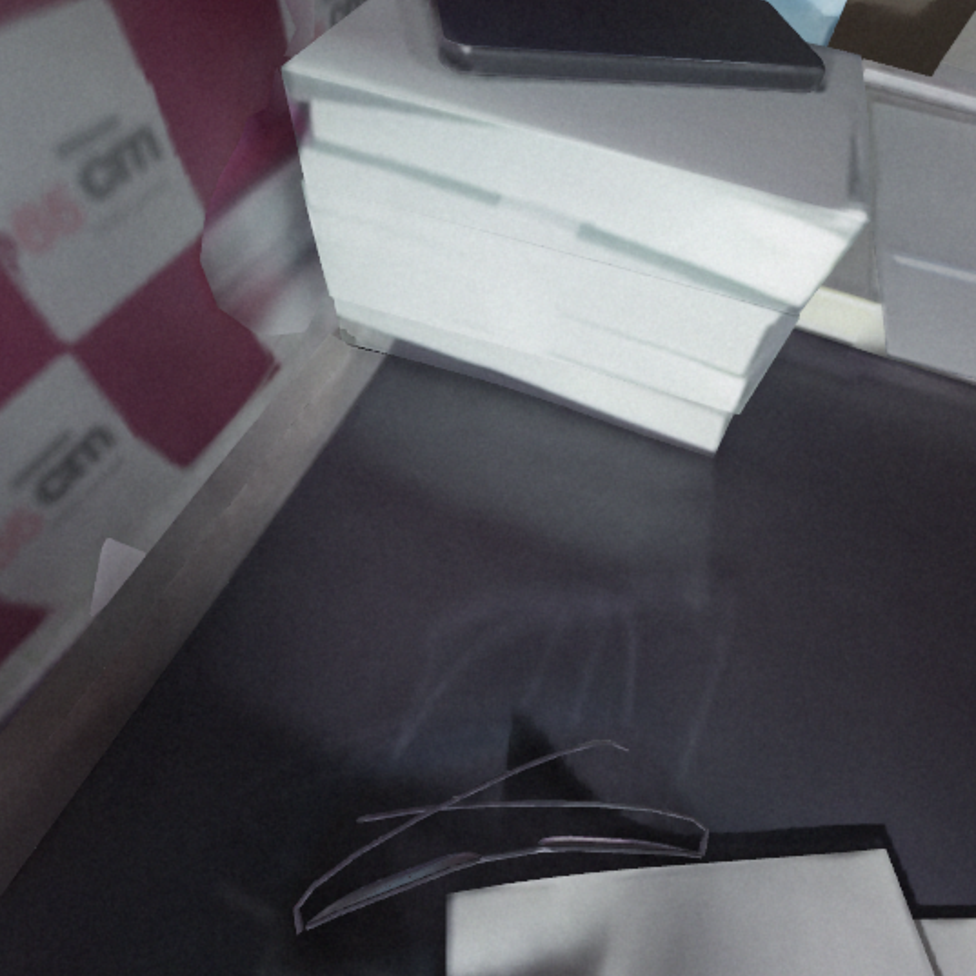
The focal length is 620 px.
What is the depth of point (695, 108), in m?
0.235
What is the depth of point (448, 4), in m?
0.238
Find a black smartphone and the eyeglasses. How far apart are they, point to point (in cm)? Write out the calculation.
Black smartphone: at (686, 35), depth ~ 24.9 cm
Eyeglasses: at (426, 876), depth ~ 15.9 cm
Offset in the image plane ~ 29.6 cm
Depth offset = 24.9 - 15.9 = 9.0 cm
Distance = sqrt(offset in the image plane**2 + depth offset**2) = sqrt(29.6**2 + 9.0**2) = 30.9 cm
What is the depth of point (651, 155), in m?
0.210
